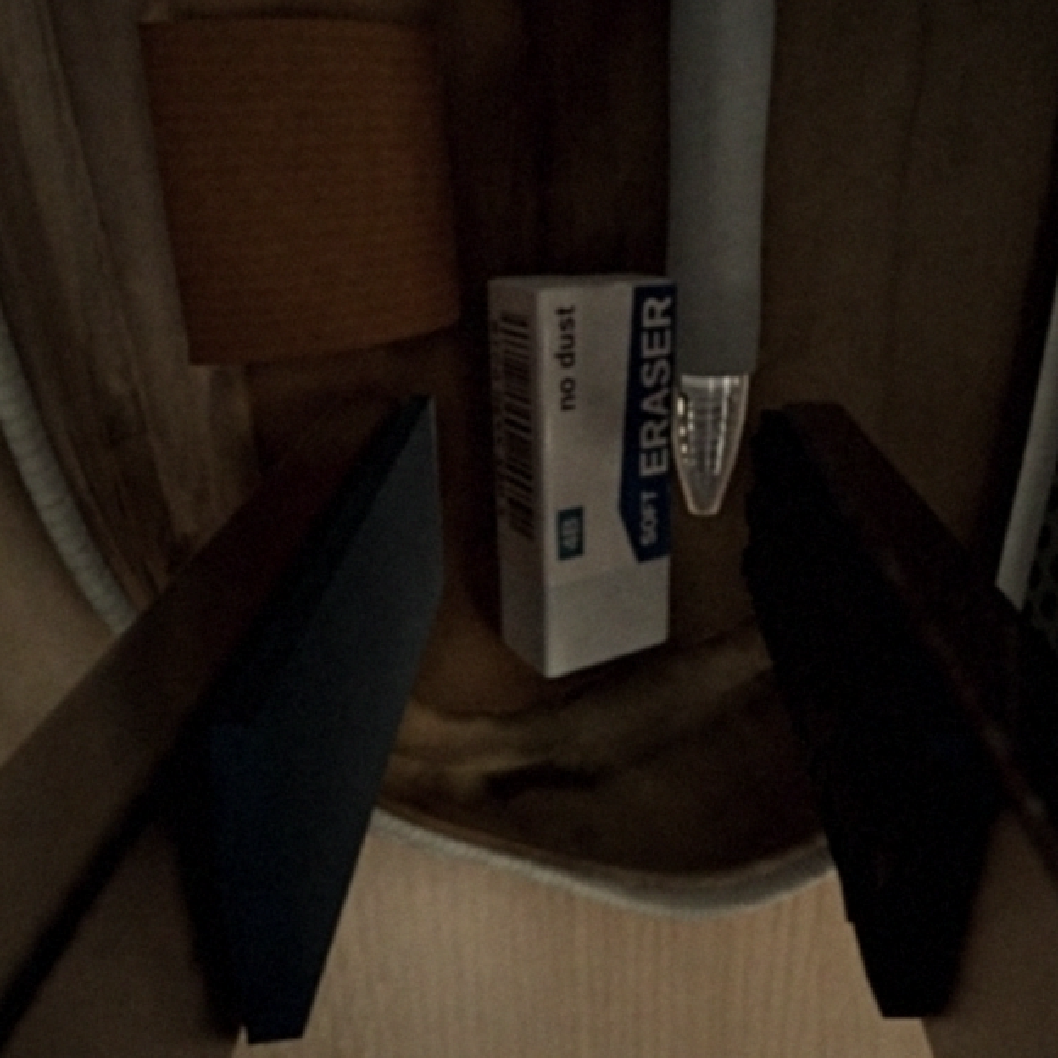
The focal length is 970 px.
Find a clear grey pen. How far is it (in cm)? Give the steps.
Position in the image: (728, 131)
Endpoints: (668, 242), (761, 243)
Apparent size = sqrt((761 - 668)^2 + (243 - 242)^2) = 93 px
Physical size ≈ 1.0 cm
Depth = focal length * physical size / apparent size = 970 * 1.0 / 93 = 10.4 cm
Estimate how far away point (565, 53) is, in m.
0.094
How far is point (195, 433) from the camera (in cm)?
8.8
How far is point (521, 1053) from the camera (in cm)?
14.1
